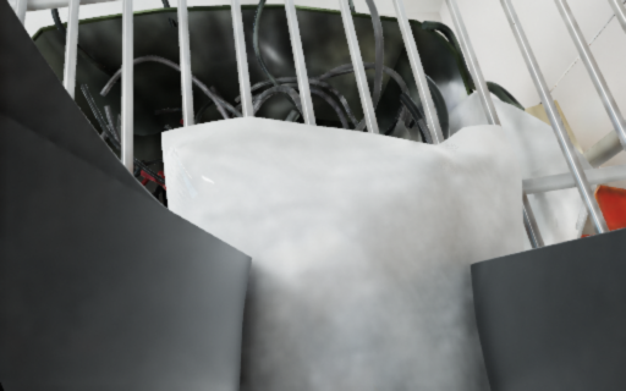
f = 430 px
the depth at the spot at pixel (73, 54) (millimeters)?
around 153 mm
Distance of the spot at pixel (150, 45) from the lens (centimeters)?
around 30.2 cm
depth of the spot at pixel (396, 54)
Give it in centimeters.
around 30.7 cm
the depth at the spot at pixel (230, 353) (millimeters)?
around 65 mm
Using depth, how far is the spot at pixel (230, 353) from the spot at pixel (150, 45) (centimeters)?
around 28.8 cm
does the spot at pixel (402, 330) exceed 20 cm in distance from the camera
nope
